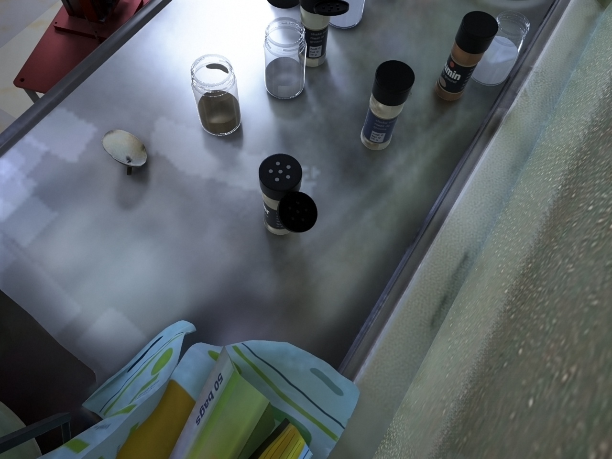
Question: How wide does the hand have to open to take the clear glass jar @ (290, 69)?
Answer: 0.050 m

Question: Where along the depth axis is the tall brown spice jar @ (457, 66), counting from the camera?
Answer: 0.573 m

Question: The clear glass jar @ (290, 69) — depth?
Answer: 0.562 m

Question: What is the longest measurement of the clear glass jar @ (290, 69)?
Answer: 0.098 m

